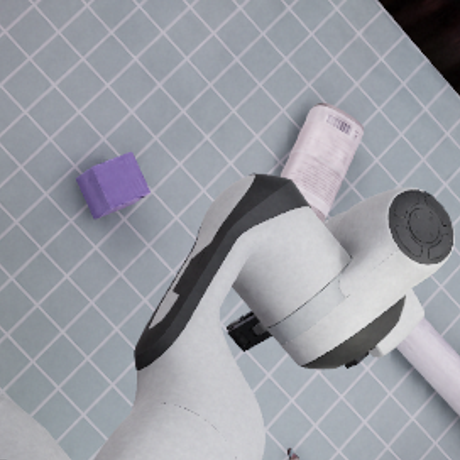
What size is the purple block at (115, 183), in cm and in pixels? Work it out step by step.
Real span ≈ 6.8 cm
Opposite edges: (84, 198), (141, 172)
Apparent span = √((141 - 84)² + (198 - 172)²) = 63 px
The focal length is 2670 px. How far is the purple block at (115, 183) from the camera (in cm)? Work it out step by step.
Distance from the camera = focal length · real span / apparent span = 2670 · 6.8 / 63 = 288.2 cm
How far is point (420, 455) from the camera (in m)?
2.991
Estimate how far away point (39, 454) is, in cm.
234.2
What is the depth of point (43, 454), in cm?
234.5
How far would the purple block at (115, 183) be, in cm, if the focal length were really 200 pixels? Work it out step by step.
Distance from the camera = focal length · real span / apparent span = 200 · 6.8 / 63 = 21.6 cm
